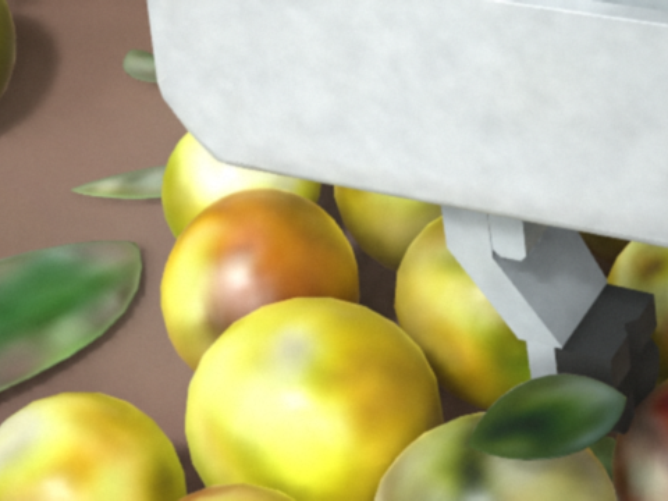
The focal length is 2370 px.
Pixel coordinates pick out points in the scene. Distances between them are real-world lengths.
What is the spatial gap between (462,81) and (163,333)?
12.3cm

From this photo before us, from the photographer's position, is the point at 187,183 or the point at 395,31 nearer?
the point at 395,31

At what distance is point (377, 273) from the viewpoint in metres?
0.45

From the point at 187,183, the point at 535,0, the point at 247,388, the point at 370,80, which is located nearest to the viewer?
the point at 535,0

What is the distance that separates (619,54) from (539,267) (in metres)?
0.06

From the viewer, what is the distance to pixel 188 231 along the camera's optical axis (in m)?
0.41

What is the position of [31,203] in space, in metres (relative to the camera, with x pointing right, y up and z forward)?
(-0.060, 0.009, 0.472)

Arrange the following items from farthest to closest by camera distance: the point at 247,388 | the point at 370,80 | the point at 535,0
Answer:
1. the point at 247,388
2. the point at 370,80
3. the point at 535,0

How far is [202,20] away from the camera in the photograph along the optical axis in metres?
0.35

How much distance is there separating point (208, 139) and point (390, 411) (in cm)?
5.1

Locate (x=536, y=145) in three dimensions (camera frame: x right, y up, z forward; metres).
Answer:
(0.029, 0.015, 0.333)

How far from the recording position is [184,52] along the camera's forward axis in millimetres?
356

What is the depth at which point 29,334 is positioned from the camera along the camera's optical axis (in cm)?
43.7

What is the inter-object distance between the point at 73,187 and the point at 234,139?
0.12 m

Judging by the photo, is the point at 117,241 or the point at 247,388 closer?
the point at 247,388

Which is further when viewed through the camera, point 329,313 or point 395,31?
point 329,313

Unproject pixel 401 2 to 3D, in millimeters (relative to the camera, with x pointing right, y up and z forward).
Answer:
(9, 35, 330)

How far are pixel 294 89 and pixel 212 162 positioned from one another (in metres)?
0.08

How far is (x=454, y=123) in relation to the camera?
33.8 centimetres

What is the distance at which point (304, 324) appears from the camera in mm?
374

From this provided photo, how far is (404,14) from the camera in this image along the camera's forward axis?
1.086 ft

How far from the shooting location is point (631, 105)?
32.1 cm
